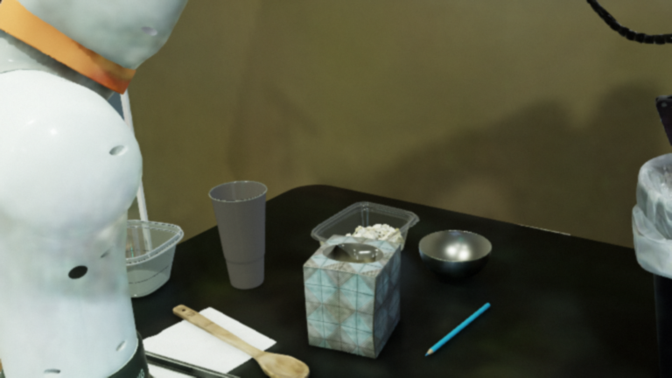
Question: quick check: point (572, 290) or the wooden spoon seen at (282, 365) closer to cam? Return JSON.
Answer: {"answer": "wooden spoon seen at (282, 365)"}

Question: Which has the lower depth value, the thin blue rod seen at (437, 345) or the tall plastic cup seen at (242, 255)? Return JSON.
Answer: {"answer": "thin blue rod"}

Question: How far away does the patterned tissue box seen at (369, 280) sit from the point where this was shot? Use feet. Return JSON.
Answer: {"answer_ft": 3.0}

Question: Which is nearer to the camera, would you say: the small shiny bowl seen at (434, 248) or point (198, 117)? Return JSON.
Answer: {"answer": "small shiny bowl seen at (434, 248)"}

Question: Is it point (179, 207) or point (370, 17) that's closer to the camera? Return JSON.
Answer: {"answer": "point (370, 17)"}

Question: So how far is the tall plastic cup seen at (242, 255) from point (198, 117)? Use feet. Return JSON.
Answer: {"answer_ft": 2.7}

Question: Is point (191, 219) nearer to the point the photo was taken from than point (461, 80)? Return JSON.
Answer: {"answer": false}

